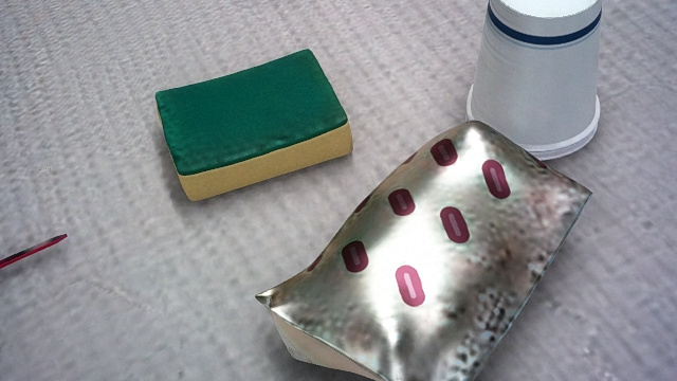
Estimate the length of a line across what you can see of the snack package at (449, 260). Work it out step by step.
Physical span ≈ 14.4 cm
Endpoints: (331, 368), (552, 168)
Span in pixels = √((552 − 331)² + (368 − 168)²) = 298 px
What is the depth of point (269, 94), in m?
0.479
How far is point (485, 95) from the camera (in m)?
0.461
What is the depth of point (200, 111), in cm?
47.5
